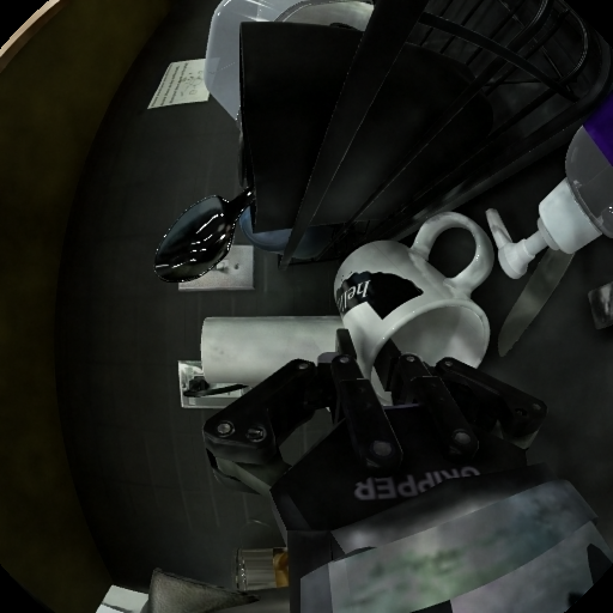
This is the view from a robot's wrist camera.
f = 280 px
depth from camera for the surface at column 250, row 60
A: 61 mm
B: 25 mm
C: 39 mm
A
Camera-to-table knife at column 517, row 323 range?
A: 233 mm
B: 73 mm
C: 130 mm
C
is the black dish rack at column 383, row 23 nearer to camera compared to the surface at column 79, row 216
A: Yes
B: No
A
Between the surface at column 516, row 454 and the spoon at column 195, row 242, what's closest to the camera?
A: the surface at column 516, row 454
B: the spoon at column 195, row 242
A
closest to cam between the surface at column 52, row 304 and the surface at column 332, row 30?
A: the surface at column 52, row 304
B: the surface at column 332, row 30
B
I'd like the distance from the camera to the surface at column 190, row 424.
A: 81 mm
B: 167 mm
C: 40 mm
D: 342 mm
D
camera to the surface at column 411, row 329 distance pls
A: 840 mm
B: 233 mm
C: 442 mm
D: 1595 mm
B
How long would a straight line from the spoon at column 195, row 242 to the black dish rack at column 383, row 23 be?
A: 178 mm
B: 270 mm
A
